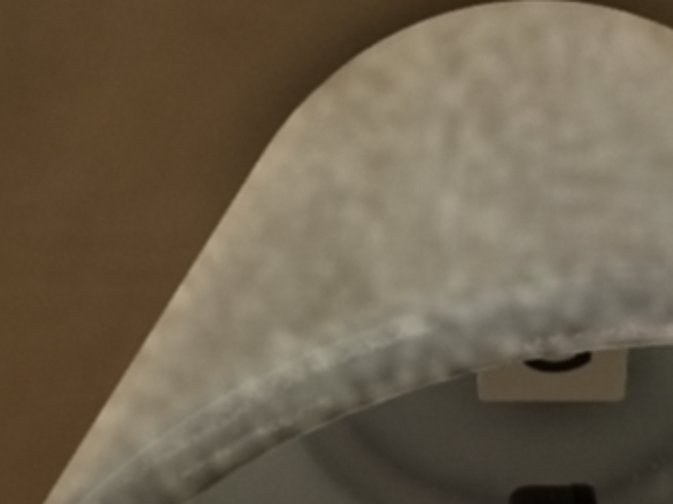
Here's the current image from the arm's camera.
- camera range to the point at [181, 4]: 14.0cm.
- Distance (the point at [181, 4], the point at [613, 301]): 10.7cm.
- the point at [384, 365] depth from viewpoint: 4.6cm.
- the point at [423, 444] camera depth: 15.2cm.
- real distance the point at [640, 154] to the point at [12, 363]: 12.2cm.
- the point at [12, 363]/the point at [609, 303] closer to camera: The point at [609, 303].
